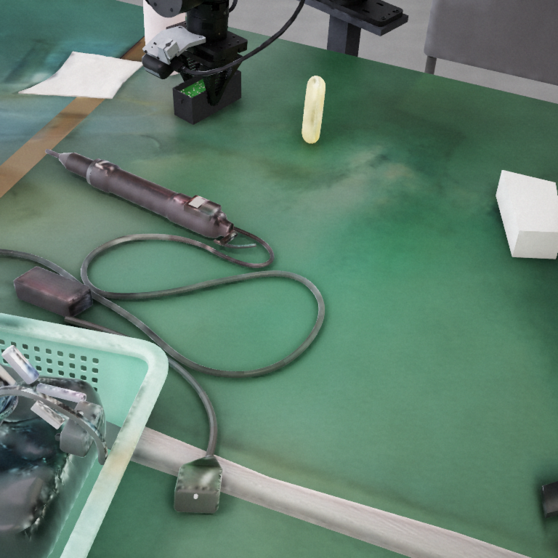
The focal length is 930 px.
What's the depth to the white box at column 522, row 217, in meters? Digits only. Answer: 1.137
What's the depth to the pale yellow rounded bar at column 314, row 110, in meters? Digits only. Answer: 1.263
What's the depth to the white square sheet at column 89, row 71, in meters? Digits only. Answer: 1.424
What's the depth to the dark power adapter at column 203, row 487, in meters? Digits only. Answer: 0.826
